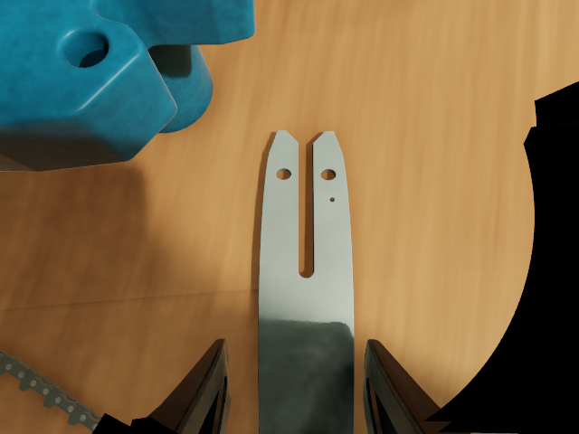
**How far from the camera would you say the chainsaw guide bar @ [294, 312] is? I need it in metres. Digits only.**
0.118

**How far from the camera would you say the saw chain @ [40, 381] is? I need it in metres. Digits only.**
0.116

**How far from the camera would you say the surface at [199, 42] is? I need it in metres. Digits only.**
0.075

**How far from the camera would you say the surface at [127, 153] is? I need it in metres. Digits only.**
0.065

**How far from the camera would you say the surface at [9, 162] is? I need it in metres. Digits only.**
0.060

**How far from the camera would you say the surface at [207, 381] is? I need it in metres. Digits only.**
0.081

